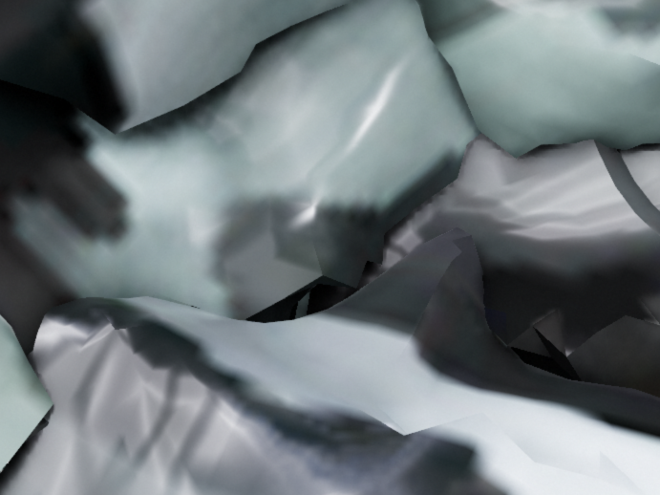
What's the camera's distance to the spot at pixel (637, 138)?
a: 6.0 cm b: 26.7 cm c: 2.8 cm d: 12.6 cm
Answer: b
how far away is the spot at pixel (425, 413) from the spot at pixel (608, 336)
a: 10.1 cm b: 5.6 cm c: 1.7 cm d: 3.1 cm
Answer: b
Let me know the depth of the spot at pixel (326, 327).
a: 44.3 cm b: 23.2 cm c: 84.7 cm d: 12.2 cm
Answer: b
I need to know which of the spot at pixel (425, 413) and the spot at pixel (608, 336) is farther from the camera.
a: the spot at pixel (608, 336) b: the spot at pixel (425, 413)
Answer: a
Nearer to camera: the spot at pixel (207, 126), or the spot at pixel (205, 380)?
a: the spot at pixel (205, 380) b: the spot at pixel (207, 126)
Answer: a
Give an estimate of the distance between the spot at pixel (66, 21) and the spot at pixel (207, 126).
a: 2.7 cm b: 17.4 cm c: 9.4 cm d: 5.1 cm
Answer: d
